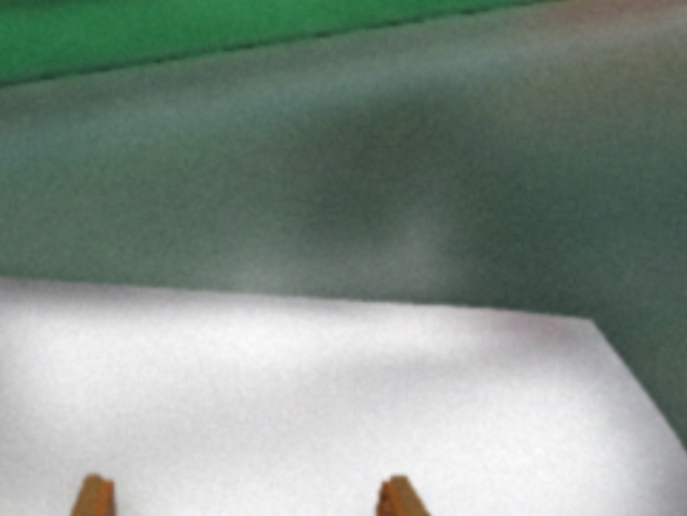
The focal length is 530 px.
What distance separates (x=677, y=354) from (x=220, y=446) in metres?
0.17

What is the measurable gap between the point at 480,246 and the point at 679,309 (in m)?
0.07

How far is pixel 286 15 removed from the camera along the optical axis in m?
0.38

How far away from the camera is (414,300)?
218 mm

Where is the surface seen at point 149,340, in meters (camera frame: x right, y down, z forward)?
(-0.068, 0.029, 0.168)

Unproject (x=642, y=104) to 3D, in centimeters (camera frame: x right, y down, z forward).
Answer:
(14.3, -7.3, 35.8)

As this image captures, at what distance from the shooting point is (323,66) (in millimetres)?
338

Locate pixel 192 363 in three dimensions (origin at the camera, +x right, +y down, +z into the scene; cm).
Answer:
(-5.2, 3.6, 16.5)

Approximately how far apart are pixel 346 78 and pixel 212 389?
0.22 meters

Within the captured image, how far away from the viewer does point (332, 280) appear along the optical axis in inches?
8.55

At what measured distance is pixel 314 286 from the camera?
0.699ft

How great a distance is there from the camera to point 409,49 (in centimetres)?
36.8

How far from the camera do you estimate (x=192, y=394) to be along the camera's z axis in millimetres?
157

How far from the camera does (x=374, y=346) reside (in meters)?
0.19

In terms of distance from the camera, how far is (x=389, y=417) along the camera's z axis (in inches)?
6.64

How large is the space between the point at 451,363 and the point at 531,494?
4.6 centimetres
